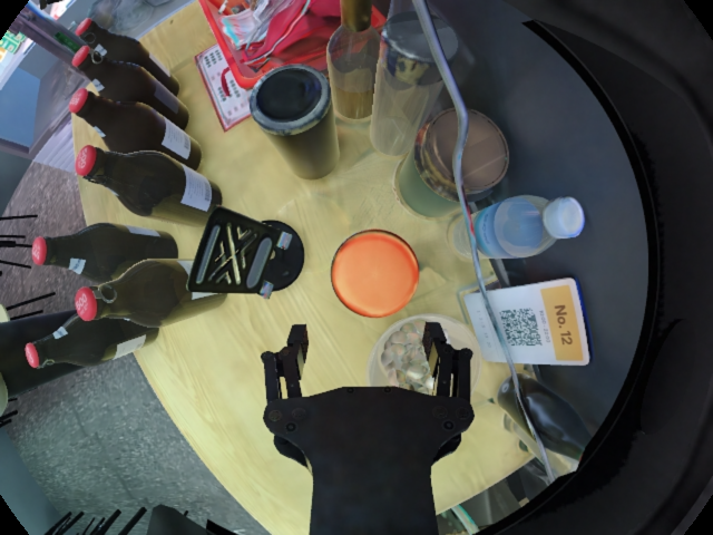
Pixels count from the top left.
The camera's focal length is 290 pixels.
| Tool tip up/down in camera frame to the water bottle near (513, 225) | Up |
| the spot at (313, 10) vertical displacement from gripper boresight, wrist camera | 26 centimetres up |
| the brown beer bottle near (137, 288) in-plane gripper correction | 21 centimetres to the left and 0 centimetres up |
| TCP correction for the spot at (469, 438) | 18 centimetres to the right and 32 centimetres down |
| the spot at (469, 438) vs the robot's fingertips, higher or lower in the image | Lower |
